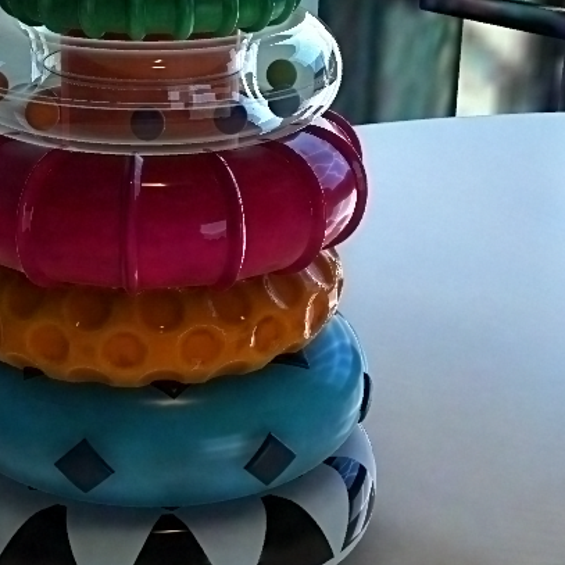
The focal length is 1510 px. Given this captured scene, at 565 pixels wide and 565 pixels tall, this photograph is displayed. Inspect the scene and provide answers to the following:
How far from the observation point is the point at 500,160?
0.664 meters

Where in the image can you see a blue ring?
(271,449)

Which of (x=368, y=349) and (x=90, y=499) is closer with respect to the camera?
(x=90, y=499)

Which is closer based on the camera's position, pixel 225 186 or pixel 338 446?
pixel 225 186

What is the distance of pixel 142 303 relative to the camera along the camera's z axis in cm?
29.7

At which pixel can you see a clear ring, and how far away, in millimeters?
(195,114), 282 millimeters

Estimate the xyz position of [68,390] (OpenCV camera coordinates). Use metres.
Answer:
(-0.043, 0.022, 0.304)

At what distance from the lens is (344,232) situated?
1.050 ft

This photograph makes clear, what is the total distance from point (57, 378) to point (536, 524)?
0.425 ft

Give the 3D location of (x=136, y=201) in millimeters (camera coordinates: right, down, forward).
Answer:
(-27, -15, 282)

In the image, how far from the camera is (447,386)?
0.439m

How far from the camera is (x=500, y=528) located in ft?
1.195

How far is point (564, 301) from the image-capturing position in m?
0.507

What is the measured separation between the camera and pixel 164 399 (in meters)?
0.302

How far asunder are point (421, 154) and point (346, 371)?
351mm

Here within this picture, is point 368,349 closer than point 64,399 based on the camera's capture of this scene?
No

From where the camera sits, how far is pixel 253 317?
0.991ft

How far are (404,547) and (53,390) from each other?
0.098 metres

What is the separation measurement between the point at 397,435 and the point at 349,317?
8.3 cm
